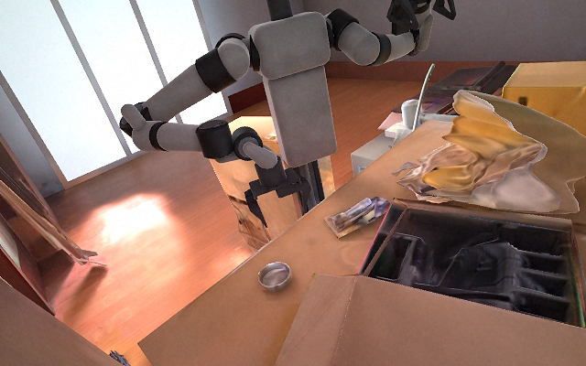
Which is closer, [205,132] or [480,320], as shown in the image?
[480,320]

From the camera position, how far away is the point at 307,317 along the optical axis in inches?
24.50

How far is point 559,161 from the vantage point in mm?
714

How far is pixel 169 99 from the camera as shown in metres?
0.814

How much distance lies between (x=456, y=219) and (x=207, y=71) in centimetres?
65.5

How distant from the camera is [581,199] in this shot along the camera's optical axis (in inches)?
33.49

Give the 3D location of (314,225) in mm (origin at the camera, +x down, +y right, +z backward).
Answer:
(120, 61, -988)

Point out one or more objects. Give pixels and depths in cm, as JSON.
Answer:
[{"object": "small plastic packet", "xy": [361, 209], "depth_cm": 94.9}, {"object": "round metal container", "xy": [270, 275], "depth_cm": 84.7}]

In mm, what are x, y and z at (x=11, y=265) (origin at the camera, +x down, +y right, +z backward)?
(431, -1464, -1820)

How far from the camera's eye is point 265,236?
1789 millimetres

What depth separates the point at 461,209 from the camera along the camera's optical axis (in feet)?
2.609

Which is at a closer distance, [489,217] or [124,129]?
[489,217]

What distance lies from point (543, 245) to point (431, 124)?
2.589 feet

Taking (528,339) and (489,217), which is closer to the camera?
(528,339)

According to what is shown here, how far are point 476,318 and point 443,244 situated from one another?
22.1cm

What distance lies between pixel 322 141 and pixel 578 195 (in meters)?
0.665

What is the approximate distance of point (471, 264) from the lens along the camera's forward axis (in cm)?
69.3

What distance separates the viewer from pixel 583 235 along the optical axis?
0.755 meters
